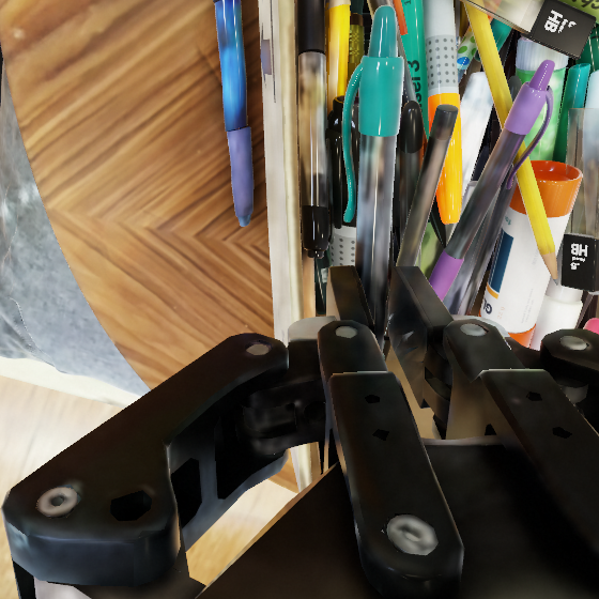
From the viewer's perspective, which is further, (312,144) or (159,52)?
(159,52)

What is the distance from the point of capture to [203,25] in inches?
10.30

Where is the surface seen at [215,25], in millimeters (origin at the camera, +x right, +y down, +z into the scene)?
(-37, -121, 262)

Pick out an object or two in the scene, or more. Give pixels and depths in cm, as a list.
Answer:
- writing instrument (379, 107): 14.3 cm
- yellow pencil (492, 75): 23.8 cm

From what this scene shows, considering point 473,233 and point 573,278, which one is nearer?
point 473,233

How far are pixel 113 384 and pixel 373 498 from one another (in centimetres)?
85.7

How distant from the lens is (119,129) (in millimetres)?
273

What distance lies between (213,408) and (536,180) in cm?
20.0

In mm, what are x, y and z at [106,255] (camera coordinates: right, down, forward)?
(-95, -22, 295)

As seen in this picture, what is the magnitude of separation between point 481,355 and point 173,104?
0.676 feet

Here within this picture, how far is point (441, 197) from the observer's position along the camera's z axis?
24.2 cm

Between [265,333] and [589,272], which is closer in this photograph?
[589,272]

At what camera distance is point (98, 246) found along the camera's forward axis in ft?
0.960

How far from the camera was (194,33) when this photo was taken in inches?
10.33

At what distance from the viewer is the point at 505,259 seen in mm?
280

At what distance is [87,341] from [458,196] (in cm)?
67.0

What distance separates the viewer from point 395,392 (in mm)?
98

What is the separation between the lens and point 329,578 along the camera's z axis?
74mm
